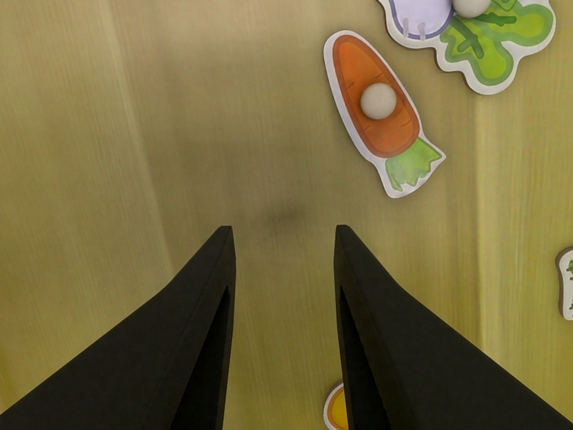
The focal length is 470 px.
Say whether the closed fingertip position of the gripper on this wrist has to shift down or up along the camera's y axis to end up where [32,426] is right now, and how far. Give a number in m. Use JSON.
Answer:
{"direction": "down", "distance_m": 0.016}

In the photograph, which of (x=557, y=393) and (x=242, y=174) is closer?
(x=242, y=174)

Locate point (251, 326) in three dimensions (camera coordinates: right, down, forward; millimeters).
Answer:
(-17, 54, 224)

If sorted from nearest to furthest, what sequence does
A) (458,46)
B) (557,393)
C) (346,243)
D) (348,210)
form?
1. (346,243)
2. (458,46)
3. (348,210)
4. (557,393)

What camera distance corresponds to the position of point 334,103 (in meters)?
0.192

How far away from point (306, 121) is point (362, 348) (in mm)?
115

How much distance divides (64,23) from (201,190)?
0.276ft

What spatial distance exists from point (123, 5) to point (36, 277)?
12.8 cm

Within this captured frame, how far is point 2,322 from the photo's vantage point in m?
0.224

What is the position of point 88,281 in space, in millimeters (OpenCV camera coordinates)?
(-92, 31, 217)

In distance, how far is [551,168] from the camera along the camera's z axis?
19.9cm

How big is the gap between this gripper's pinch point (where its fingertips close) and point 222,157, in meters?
0.090

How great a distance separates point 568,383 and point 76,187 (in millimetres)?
253

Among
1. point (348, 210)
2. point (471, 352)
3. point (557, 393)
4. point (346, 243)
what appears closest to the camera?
point (471, 352)

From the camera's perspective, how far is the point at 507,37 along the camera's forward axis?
0.591ft

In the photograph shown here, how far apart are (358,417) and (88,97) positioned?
0.535ft

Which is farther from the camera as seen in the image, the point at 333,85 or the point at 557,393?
the point at 557,393

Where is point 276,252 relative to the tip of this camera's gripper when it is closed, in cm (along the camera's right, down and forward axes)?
(-0.4, 1.0, 9.4)

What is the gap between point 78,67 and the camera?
18.8 cm

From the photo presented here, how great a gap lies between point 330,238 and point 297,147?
4.4 centimetres

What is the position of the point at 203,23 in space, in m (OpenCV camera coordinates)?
(-0.033, -0.075, 0.183)

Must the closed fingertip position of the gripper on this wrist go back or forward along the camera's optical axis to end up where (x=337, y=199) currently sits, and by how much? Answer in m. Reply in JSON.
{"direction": "forward", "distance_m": 0.086}

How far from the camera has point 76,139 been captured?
0.646 ft

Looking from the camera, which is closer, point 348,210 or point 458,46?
point 458,46

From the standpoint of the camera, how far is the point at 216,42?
0.607 ft

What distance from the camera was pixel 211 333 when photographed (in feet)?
0.341

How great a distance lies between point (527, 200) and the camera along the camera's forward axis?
8.02 inches
